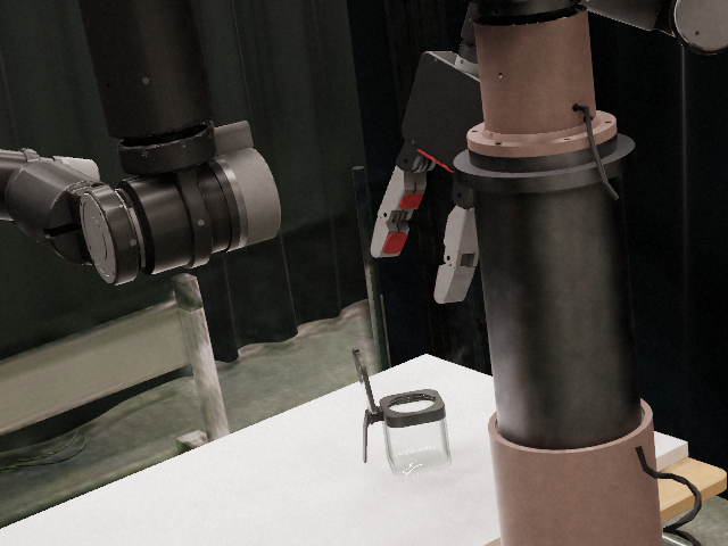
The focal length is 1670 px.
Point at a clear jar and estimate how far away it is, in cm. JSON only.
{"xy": [410, 411], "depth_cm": 204.8}
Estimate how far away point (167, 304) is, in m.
3.654
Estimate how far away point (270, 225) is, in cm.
127.3
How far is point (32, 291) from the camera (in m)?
3.790
